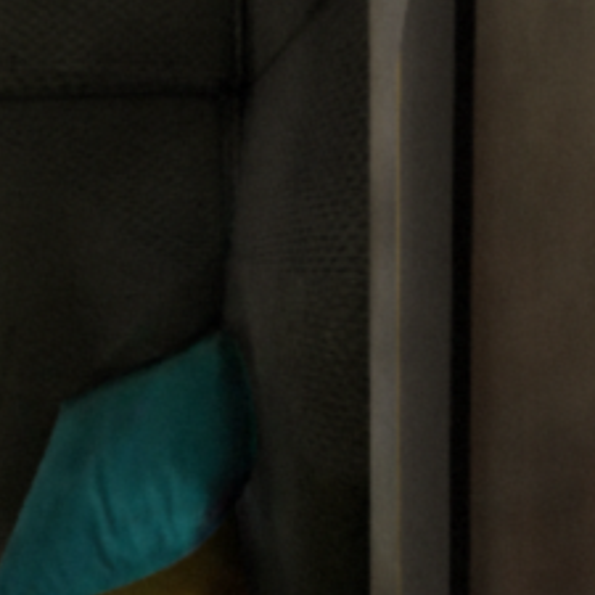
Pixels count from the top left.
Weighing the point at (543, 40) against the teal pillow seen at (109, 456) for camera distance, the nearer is the point at (543, 40).
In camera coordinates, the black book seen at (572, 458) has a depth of 78 mm.
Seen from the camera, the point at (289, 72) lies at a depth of 716 mm.
